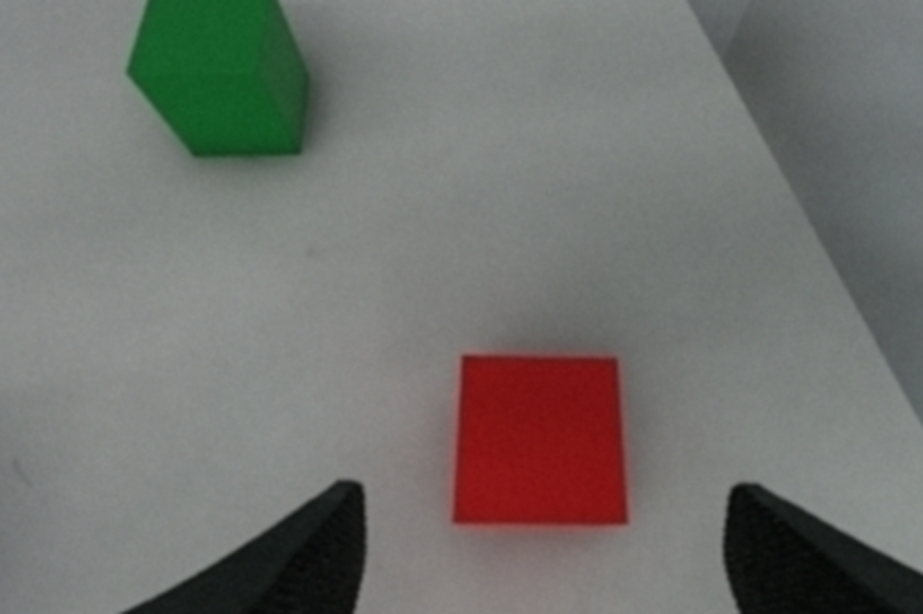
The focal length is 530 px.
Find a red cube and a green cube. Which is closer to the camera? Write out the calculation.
Red cube: at (520, 477), depth ≈ 14.9 cm
Green cube: at (233, 37), depth ≈ 20.8 cm
Compare the depths: 14.9 < 20.8
Closer to the camera: red cube
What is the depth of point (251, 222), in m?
0.23
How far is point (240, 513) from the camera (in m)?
0.19
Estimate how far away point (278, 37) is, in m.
0.23
